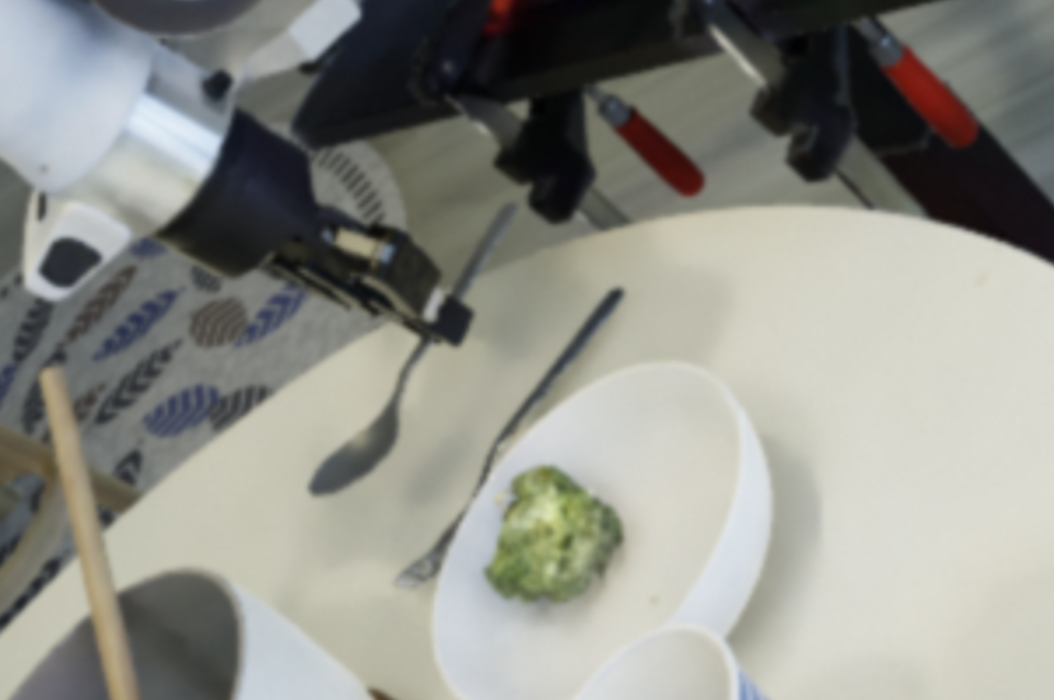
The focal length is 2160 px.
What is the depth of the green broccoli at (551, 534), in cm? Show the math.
True size ≈ 6.1 cm
Endpoints: (504, 598), (585, 490)
Size in pixels = √((585 - 504)² + (598 - 490)²) = 135 px
Distance from the camera = focal length × true size / size in pixels = 2160 × 6.1 / 135 = 97.6 cm
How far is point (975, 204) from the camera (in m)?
1.307
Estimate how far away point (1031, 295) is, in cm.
95.3
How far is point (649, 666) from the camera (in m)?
0.795
